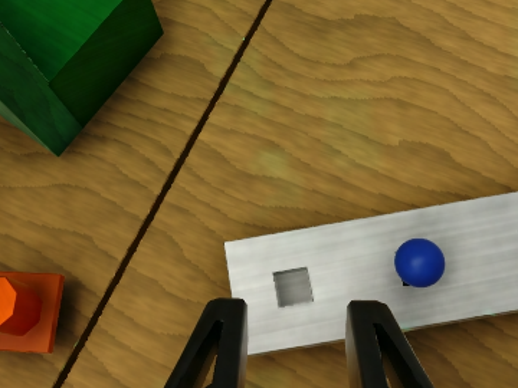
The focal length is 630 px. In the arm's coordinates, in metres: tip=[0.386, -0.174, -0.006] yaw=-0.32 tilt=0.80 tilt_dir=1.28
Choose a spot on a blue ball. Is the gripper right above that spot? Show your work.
Blue ball: pixel (425, 263)
Where the gripper would land: (301, 329)
Offset right in the image ≈ 0.024 m
Offset up in the image ≈ 0.012 m
Image right, in the arm's axes = (cos(yaw), sin(yaw)) = (cos(-0.32), sin(-0.32)) = (0.949, -0.315)
Image up, in the arm's axes = (-sin(yaw), cos(yaw)) = (0.315, 0.949)
Move = offset right × image right + offset up × image up = 0.024 × (0.949, -0.315) + 0.012 × (0.315, 0.949) = (0.027, 0.004) m
Target = tip + move = (0.386, -0.174) + (0.027, 0.004) = (0.413, -0.170) m
Length of the move = √(0.027² + 0.004²) = 0.027 m
Lined up (within 0.02 m)? 0.027 ≥ 0.02, so no
